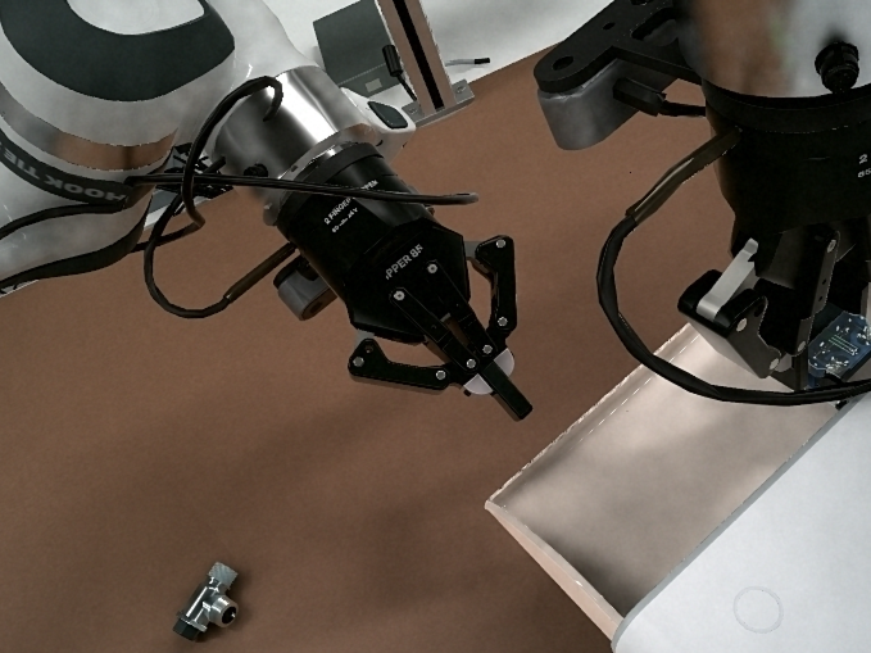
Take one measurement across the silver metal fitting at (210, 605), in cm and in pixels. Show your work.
True size ~ 3.8 cm
Opposite edges: (193, 592), (232, 622)
Size in pixels = sqrt((232 - 193)**2 + (622 - 592)**2) = 49 px
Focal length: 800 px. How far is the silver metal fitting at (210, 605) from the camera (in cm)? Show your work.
Distance from the camera = focal length * true size / size in pixels = 800 * 3.8 / 49 = 62.0 cm
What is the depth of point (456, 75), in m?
0.972
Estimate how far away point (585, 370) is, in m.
0.659
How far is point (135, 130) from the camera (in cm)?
40.5
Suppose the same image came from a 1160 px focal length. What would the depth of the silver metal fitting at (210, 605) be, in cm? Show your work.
Distance from the camera = focal length * true size / size in pixels = 1160 * 3.8 / 49 = 90.0 cm
